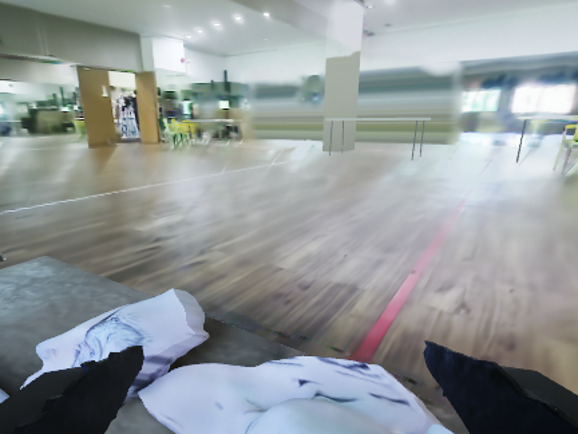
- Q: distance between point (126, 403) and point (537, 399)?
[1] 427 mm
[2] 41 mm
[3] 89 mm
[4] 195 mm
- [1] 427 mm
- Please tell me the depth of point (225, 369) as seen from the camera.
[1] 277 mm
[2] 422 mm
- [2] 422 mm
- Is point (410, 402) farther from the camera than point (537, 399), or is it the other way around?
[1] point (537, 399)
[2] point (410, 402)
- [2] point (410, 402)
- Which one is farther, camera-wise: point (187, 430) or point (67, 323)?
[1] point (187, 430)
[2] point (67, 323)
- [2] point (67, 323)
